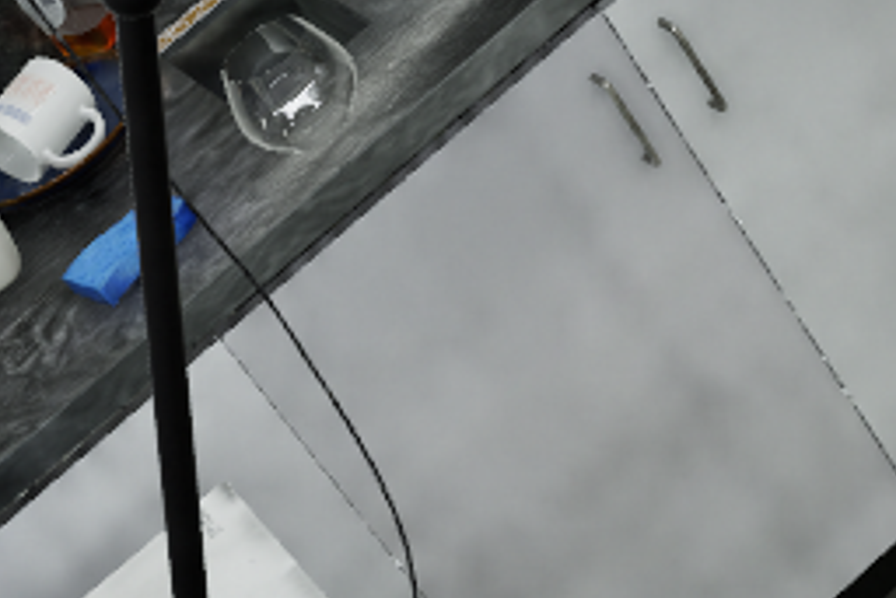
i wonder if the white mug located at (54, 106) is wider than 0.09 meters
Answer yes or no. Yes.
